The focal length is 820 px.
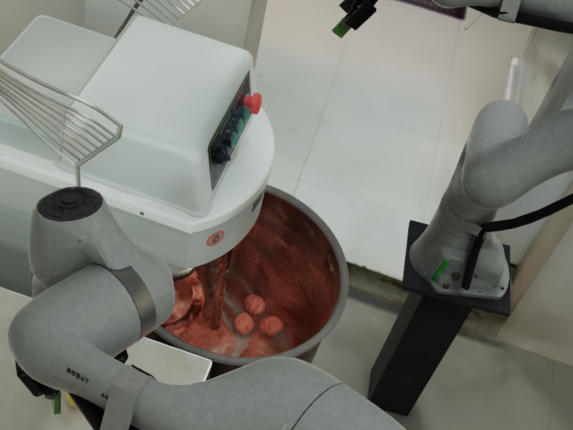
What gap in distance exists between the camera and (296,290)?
6.355 ft

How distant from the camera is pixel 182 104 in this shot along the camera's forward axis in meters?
1.335

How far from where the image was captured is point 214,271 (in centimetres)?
198.3

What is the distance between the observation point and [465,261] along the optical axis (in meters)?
1.730

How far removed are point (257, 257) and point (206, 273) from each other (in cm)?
12.9

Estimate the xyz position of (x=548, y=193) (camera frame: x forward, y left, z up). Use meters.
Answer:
(2.248, -0.708, 0.058)

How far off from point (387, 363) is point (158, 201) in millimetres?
924

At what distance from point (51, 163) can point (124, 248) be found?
58.2 centimetres

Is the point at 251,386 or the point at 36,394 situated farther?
the point at 36,394

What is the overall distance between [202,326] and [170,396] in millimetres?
1139

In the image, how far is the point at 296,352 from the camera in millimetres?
1544

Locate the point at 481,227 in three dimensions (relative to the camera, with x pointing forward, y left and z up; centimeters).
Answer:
(164.8, -38.8, -2.4)

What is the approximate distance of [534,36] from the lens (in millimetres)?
2479

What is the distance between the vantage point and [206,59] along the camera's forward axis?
1419 mm

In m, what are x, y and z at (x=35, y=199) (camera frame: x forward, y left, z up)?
(1.430, 0.440, 0.027)

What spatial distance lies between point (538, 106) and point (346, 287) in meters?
0.765

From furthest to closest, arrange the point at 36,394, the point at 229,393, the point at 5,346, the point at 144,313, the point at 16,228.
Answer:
the point at 16,228, the point at 5,346, the point at 36,394, the point at 144,313, the point at 229,393

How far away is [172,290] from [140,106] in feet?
1.738

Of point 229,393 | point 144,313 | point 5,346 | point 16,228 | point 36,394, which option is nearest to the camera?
point 229,393

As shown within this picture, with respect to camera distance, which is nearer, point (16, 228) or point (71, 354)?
point (71, 354)

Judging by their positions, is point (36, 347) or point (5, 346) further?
point (5, 346)

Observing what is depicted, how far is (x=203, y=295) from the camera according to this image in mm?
1816

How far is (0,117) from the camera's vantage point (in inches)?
53.17
